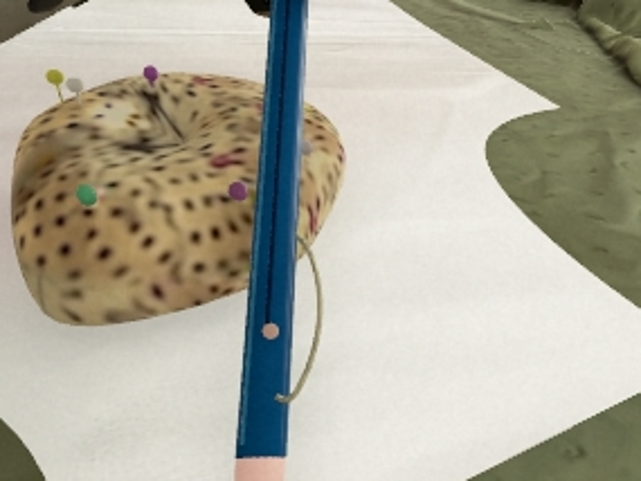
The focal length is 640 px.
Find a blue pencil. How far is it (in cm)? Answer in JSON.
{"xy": [289, 41], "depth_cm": 11.2}
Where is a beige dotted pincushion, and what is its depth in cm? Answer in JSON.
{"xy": [158, 176], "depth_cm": 13.1}
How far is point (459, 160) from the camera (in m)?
0.211
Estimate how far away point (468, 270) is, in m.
0.153
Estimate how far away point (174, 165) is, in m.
0.135
